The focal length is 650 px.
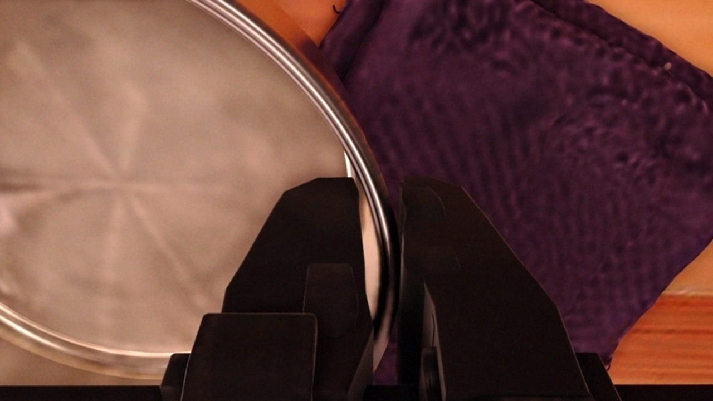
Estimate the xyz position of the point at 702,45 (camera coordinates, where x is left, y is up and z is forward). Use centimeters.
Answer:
(-7.5, 3.3, 13.9)

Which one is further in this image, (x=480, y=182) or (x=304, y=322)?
(x=480, y=182)

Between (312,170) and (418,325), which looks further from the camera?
(312,170)

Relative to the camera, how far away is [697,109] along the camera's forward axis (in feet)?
0.436

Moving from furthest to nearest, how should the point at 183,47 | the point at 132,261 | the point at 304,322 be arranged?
1. the point at 132,261
2. the point at 183,47
3. the point at 304,322

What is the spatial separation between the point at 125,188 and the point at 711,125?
11.8 centimetres

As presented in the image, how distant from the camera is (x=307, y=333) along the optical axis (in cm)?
6.5

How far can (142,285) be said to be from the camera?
0.131 metres

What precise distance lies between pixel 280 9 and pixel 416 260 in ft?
0.150

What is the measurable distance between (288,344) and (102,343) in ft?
0.301

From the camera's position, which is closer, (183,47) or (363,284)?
(363,284)

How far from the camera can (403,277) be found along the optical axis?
0.078 m

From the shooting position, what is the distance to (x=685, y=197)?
14.4 cm

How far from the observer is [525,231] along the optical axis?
0.490 ft

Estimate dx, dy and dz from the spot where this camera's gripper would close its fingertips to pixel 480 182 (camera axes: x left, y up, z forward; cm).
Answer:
(-2.3, 1.0, 3.3)

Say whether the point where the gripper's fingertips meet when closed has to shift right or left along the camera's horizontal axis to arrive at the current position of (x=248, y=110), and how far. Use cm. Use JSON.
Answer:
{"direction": "left", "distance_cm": 2.2}

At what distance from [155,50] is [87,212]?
0.118 feet

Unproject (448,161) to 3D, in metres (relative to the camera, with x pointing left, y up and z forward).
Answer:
(-0.019, 0.008, 0.136)

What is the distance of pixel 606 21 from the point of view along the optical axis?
13.2cm

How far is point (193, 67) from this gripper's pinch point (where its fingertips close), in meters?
0.041

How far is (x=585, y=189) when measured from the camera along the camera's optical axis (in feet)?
0.468

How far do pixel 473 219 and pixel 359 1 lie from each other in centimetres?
5.8

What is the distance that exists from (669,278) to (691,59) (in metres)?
0.052

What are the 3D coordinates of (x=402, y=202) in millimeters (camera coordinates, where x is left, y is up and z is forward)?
(-7, 0, 94)

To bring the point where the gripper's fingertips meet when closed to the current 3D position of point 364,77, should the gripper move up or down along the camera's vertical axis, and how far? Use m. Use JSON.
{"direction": "up", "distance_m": 0.030}

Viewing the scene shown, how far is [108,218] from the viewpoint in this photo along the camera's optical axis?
0.404ft

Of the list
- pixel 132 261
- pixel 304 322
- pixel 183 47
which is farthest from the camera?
pixel 132 261
